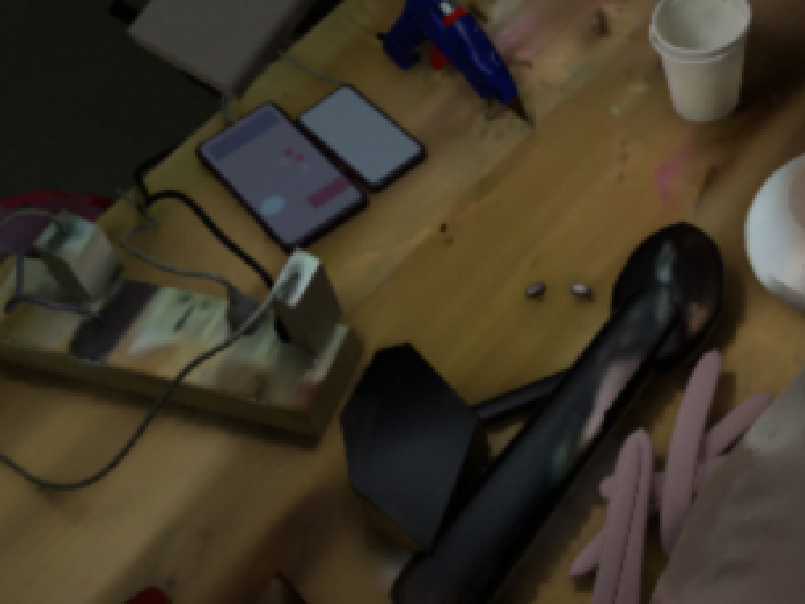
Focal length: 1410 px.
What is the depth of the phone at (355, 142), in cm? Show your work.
True size ~ 6.0 cm
Edges: (335, 163), (385, 113)
Size in pixels = sqrt((385 - 335)**2 + (163 - 113)**2) = 71 px
Depth = focal length * true size / size in pixels = 1410 * 6.0 / 71 = 119.2 cm
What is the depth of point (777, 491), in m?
0.830
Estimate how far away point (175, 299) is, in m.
1.036
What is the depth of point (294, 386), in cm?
97.7
